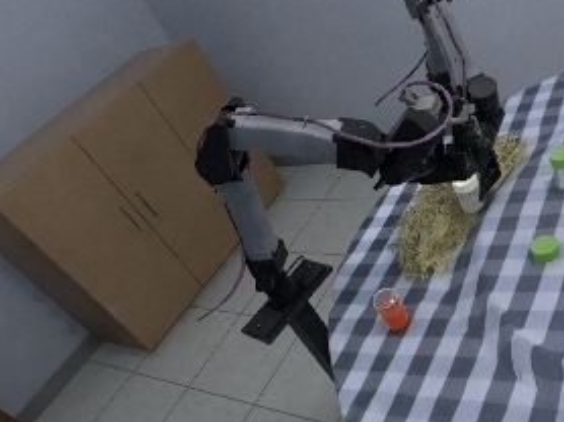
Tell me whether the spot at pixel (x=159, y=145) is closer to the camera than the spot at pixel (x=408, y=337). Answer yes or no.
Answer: No.
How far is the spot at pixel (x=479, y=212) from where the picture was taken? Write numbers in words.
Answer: One hundred fifteen centimetres.
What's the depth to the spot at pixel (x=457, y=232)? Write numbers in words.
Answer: One hundred fourteen centimetres.
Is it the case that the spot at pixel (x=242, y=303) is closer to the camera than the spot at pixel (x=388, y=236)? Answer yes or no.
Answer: No.
